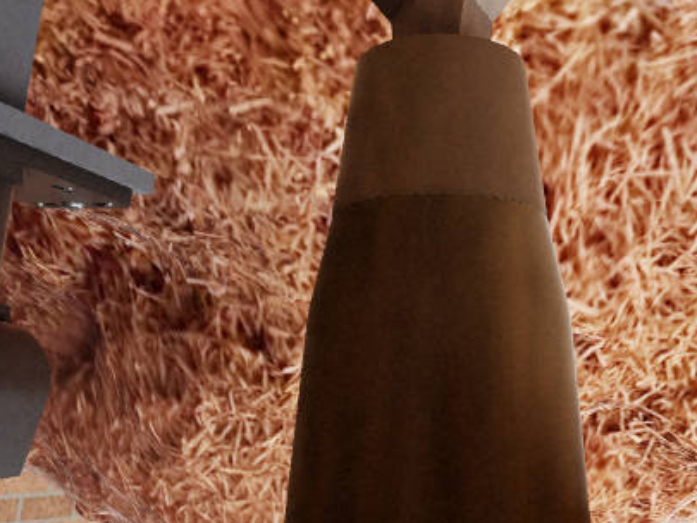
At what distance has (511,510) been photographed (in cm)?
6.7

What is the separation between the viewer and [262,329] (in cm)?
69.6

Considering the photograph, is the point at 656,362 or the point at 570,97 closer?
the point at 570,97

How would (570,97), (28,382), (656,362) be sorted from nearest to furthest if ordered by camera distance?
(28,382) → (570,97) → (656,362)

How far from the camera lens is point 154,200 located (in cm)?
65.5

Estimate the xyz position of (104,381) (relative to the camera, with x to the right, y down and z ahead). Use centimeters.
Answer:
(-23.6, 11.6, 81.3)

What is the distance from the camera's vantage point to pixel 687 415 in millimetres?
659

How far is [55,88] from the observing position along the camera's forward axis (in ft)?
2.03

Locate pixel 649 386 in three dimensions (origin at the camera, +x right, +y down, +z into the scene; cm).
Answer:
(25.1, 10.4, 65.5)

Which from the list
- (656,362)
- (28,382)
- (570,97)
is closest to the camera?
(28,382)

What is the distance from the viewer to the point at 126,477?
0.82 metres

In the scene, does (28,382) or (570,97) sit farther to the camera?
(570,97)

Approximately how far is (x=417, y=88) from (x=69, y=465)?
35.15 inches

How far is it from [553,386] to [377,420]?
1.6cm

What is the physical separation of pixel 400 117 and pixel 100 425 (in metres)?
0.81

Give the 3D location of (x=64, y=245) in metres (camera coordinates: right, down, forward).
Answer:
(-0.251, -0.015, 0.746)

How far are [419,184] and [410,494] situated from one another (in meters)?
0.03

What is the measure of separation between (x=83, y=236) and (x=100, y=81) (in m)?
0.18

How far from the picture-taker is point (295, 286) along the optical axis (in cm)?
66.0

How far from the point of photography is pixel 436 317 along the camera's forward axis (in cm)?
7.0

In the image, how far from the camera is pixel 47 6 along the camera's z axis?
0.57m
